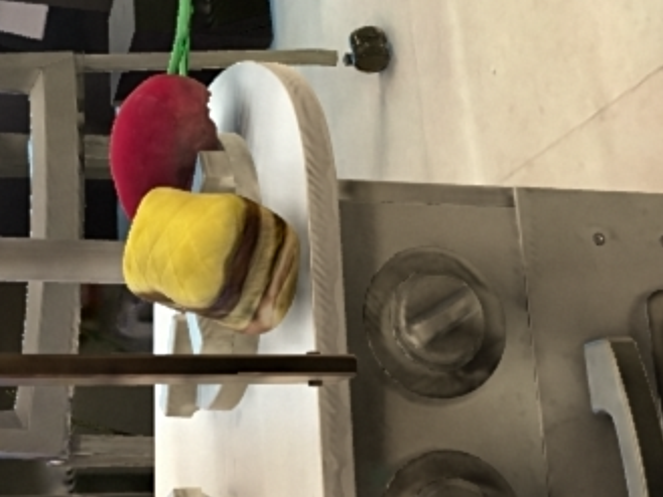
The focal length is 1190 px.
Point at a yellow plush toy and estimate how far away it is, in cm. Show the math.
Location: (192, 246)
Edge pixels: (195, 313), (235, 195)
Apparent size = √((235 - 195)² + (313 - 195)²) = 125 px
Physical size ≈ 4.7 cm
Distance from the camera = focal length × physical size / apparent size = 1190 × 4.7 / 125 = 44.7 cm
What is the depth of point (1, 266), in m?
0.681
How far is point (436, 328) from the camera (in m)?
0.445
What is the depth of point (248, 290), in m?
0.445
